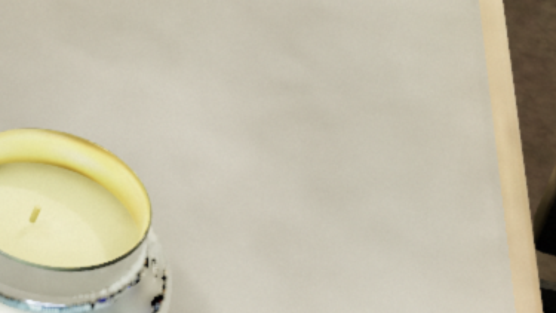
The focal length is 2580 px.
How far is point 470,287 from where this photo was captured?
83.2 centimetres

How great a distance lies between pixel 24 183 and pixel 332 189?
14.0 cm

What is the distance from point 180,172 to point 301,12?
108mm

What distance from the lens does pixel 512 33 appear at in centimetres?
226.4

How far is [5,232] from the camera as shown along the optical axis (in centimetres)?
72.8

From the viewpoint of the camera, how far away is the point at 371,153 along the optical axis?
34.29 inches

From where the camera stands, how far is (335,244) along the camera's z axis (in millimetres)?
832

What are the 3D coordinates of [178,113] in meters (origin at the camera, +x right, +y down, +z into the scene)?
(-0.033, -0.014, 0.861)

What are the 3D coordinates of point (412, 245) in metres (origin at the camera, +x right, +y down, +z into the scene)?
(0.044, 0.029, 0.840)

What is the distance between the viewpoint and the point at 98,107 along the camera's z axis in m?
0.853

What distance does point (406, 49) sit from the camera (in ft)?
3.018

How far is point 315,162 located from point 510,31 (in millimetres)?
1422

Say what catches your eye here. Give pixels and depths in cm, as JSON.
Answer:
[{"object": "silver jar", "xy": [6, 257], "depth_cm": 70.1}]

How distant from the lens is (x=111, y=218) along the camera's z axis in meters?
0.743

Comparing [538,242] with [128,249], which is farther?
[538,242]

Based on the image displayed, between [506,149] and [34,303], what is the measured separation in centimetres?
23.7
